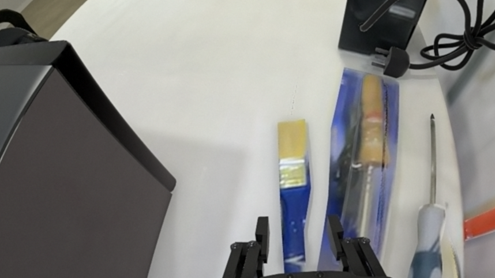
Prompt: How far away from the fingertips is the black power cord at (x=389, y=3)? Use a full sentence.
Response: The black power cord at (x=389, y=3) lies roughly 9.3 inches from the fingertips.

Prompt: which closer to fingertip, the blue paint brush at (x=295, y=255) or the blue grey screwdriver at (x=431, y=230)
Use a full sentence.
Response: Checking the blue paint brush against the blue grey screwdriver, the one nearer my gripper is the blue paint brush.

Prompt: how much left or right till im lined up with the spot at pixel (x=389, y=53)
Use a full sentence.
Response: To line the gripper up with the spot at pixel (x=389, y=53), it needs to move 4.9 inches to the right.

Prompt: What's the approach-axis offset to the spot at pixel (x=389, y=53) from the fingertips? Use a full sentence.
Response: The approach depth from the fingertips to the spot at pixel (x=389, y=53) is about 6.6 inches.

